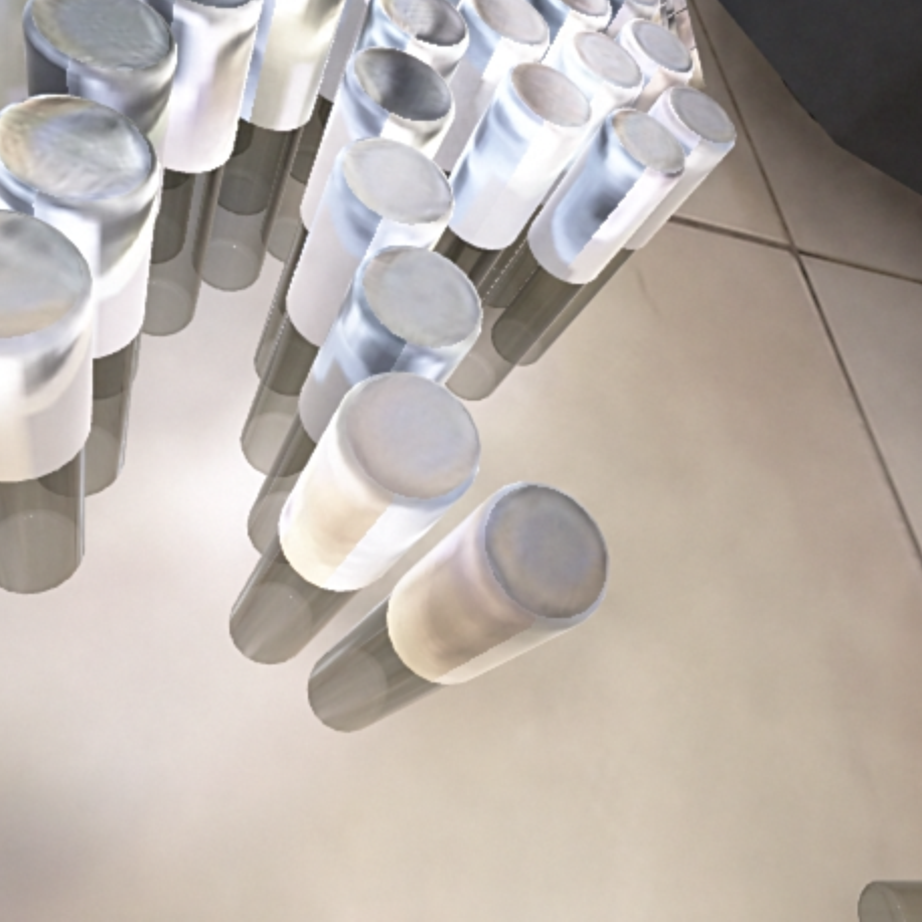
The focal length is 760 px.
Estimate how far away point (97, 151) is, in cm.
8.5
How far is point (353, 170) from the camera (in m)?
0.10
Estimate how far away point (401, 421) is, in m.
0.08
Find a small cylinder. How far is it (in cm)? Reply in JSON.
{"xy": [596, 210], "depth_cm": 13.9}
